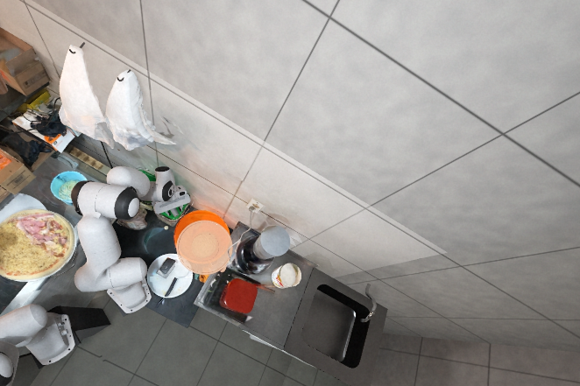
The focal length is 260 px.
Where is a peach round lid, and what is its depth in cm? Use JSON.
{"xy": [204, 237], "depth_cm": 155.1}
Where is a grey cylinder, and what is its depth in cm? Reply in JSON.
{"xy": [267, 244], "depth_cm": 128.7}
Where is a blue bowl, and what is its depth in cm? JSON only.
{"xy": [57, 179], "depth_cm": 134.2}
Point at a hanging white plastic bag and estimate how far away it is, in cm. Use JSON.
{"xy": [124, 128], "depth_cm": 102.6}
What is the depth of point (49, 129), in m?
1.25
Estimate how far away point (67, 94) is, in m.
0.96
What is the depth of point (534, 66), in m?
0.48
